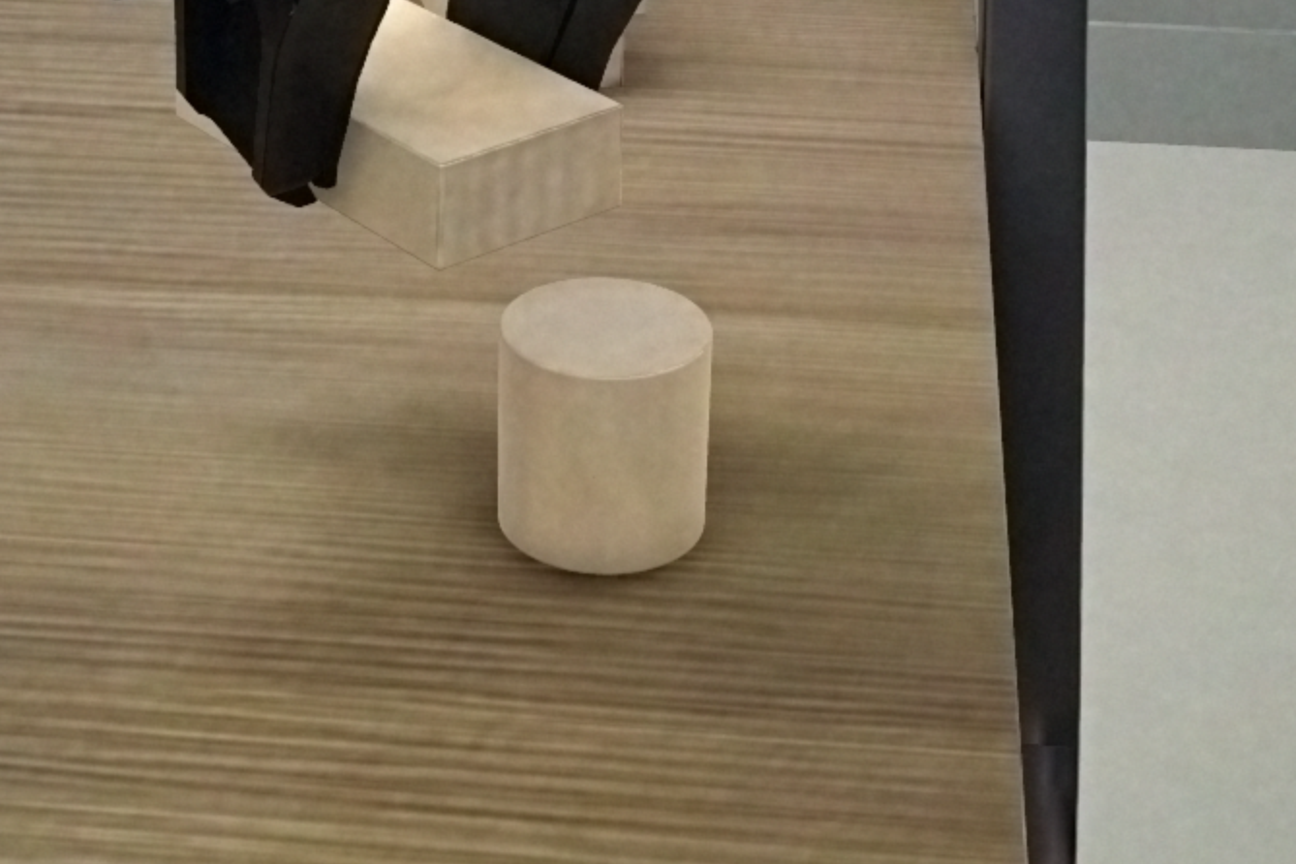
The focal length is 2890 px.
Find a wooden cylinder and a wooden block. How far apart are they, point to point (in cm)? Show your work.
Wooden cylinder: at (628, 401), depth ~ 37.4 cm
Wooden block: at (537, 154), depth ~ 36.1 cm
Gap in the image plane ~ 3.4 cm
Depth gap = 37.4 - 36.1 = 1.3 cm
Straight-line distance = sqrt(gap in the image plane**2 + depth gap**2) = sqrt(3.4**2 + 1.3**2) = 3.6 cm
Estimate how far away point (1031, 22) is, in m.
0.549
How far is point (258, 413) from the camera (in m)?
0.424
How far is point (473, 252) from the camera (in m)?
0.360
